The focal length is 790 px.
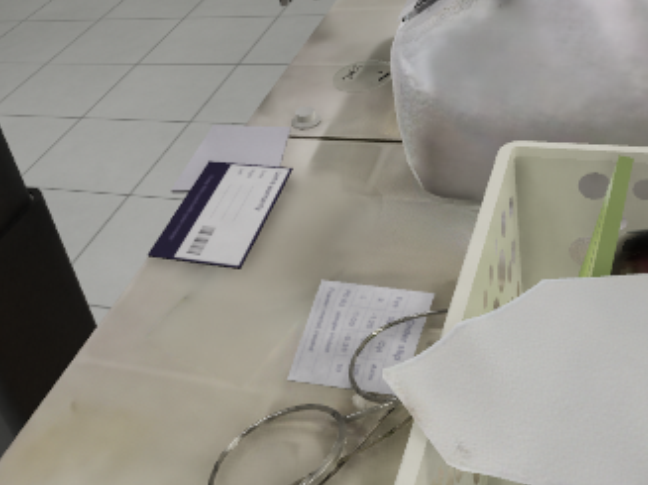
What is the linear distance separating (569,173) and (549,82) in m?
0.065

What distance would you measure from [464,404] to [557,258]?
148 millimetres

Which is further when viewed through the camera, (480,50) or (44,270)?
(44,270)

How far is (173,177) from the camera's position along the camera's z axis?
2.183 meters

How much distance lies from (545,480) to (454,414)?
0.027 m

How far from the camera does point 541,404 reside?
211 mm

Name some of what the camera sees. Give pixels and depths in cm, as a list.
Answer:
- white prescription slip [357, 315]: 36.4 cm

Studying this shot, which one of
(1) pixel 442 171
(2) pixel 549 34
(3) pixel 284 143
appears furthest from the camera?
(3) pixel 284 143

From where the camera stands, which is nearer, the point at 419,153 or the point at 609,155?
the point at 609,155

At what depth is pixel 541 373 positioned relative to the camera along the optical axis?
0.215 m

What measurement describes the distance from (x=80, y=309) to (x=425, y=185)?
20.41 inches

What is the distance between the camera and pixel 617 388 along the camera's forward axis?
0.682ft

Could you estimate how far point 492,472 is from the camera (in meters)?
0.202

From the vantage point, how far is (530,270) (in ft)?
1.151

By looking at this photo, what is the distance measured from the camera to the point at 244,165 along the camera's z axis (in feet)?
1.558

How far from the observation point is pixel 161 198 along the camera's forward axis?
6.897ft

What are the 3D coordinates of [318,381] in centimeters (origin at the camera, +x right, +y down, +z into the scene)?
(-0.3, 5.9, 33.6)

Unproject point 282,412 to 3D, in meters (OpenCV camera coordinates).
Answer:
(-0.017, 0.068, 0.315)
